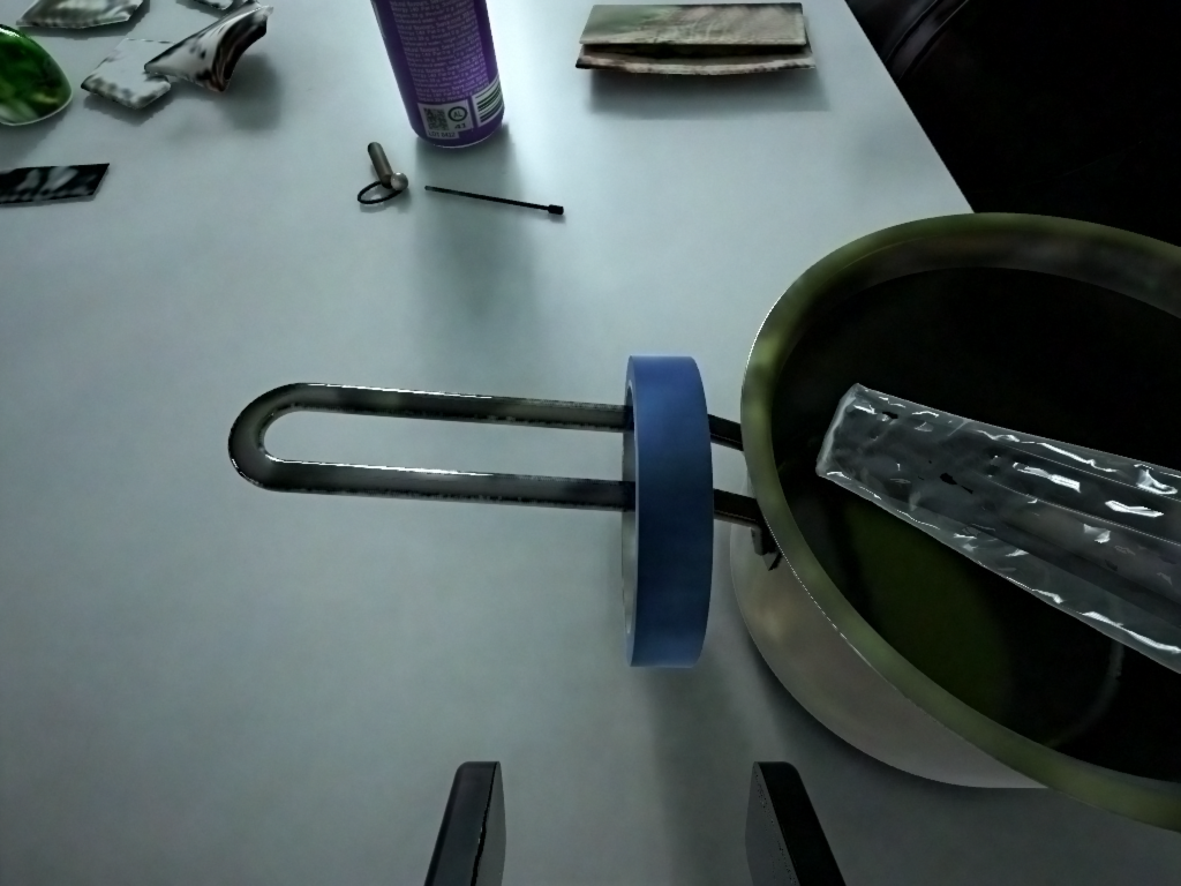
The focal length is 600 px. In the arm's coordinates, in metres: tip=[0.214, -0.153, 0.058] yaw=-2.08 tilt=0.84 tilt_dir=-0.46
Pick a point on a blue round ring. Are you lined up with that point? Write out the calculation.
Blue round ring: at (653, 384)
Spot straight below the gripper: (626, 796)
Error right in the picture: about 0.010 m
Error up in the picture: about 0.093 m
Picture right, in the arm's axes = (cos(yaw), sin(yaw)) = (cos(-2.08), sin(-2.08)) = (-0.487, -0.873)
Picture up, in the arm's axes = (-sin(yaw), cos(yaw)) = (0.873, -0.487)
Move = error right * picture right + error up * picture up = 0.010 * (-0.487, -0.873) + 0.093 * (0.873, -0.487) = (0.076, -0.054) m
Target = tip + move = (0.214, -0.153) + (0.076, -0.054) = (0.290, -0.207) m
Distance to move = sqrt(0.076^2 + (-0.054)^2) = 0.093 m
Lined up (within 0.02 m)? 0.093 >= 0.02, so no
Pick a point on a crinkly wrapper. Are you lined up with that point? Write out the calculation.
Crinkly wrapper: at (1003, 513)
Spot straight below the gripper: (626, 796)
Error right in the picture: about 0.113 m
Error up in the picture: about 0.071 m
Picture right, in the arm's axes = (cos(yaw), sin(yaw)) = (cos(-2.08), sin(-2.08)) = (-0.487, -0.873)
Picture up, in the arm's axes = (-sin(yaw), cos(yaw)) = (0.873, -0.487)
Move = error right * picture right + error up * picture up = 0.113 * (-0.487, -0.873) + 0.071 * (0.873, -0.487) = (0.007, -0.133) m
Target = tip + move = (0.214, -0.153) + (0.007, -0.133) = (0.221, -0.286) m
Distance to move = sqrt(0.007^2 + (-0.133)^2) = 0.133 m
Lined up (within 0.02 m)? 0.133 >= 0.02, so no
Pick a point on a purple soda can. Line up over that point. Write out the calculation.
Purple soda can: at (451, 55)
Spot straight below the gripper: (626, 796)
Error right in the picture: about -0.092 m
Error up in the picture: about 0.374 m
Picture right, in the arm's axes = (cos(yaw), sin(yaw)) = (cos(-2.08), sin(-2.08)) = (-0.487, -0.873)
Picture up, in the arm's axes = (-sin(yaw), cos(yaw)) = (0.873, -0.487)
Move = error right * picture right + error up * picture up = -0.092 * (-0.487, -0.873) + 0.374 * (0.873, -0.487) = (0.371, -0.102) m
Target = tip + move = (0.214, -0.153) + (0.371, -0.102) = (0.585, -0.255) m
Distance to move = sqrt(0.371^2 + (-0.102)^2) = 0.385 m
Already lined up (within 0.02 m)? 0.385 >= 0.02, so no
